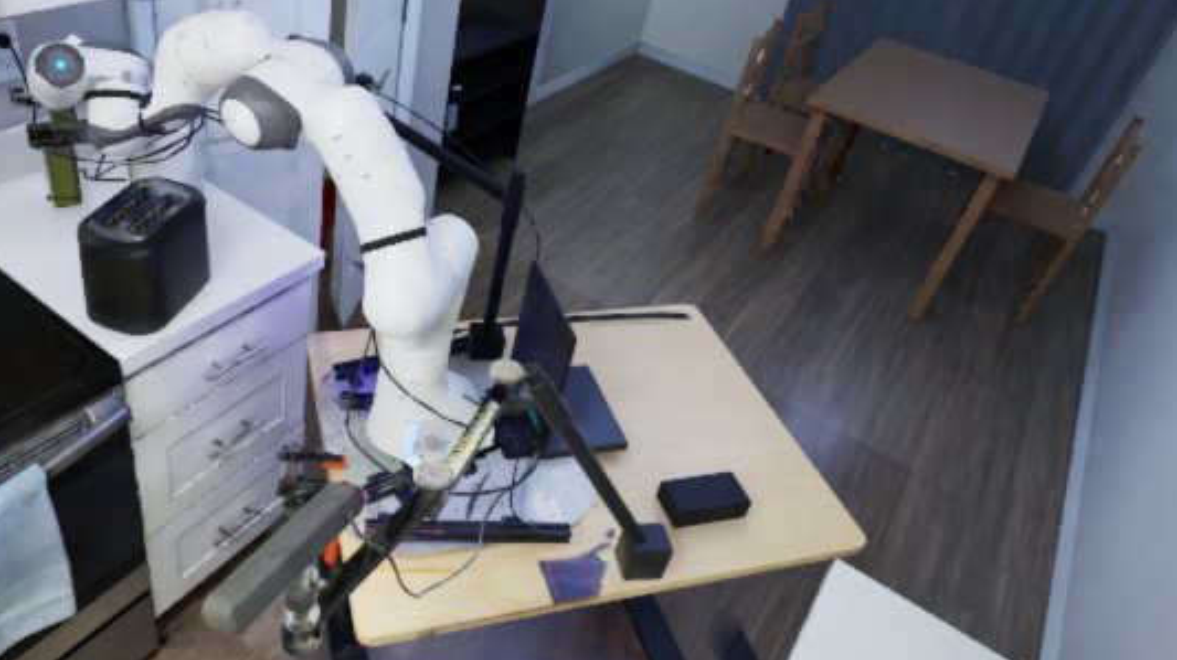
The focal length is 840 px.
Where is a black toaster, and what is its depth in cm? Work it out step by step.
Location: (151, 261)
Endpoints: (137, 179), (151, 333)
Size in pixels = √((151 − 137)² + (333 − 179)²) = 155 px
Real size ≈ 28.4 cm
Distance from the camera = focal length × real size ÷ size in pixels = 840 × 28.4 ÷ 155 = 153.9 cm
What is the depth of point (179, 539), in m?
1.841
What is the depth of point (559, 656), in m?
2.093
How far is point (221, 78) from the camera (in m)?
1.196
